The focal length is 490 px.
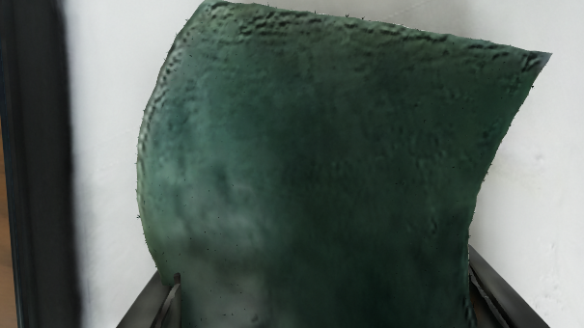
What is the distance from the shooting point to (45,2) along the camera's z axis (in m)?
0.127

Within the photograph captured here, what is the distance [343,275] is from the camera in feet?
0.298

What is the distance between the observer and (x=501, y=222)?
0.462ft

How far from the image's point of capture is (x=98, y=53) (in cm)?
13.6

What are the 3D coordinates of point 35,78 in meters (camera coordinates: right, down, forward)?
(-0.063, -0.021, 0.120)

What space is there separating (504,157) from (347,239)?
73mm

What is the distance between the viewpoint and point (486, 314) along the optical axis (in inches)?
3.47

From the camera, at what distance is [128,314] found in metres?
0.085

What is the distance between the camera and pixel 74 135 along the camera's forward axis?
0.439 feet

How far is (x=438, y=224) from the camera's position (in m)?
0.090

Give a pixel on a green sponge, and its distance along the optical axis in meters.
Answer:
(265, 190), 0.090 meters

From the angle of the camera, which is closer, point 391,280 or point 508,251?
point 391,280

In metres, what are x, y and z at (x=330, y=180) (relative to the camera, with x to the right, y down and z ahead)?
(0.007, 0.003, 0.089)

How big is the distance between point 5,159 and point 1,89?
0.63 inches

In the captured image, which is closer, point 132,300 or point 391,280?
point 391,280

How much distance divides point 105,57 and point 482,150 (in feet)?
0.335

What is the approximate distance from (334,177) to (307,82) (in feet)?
0.058
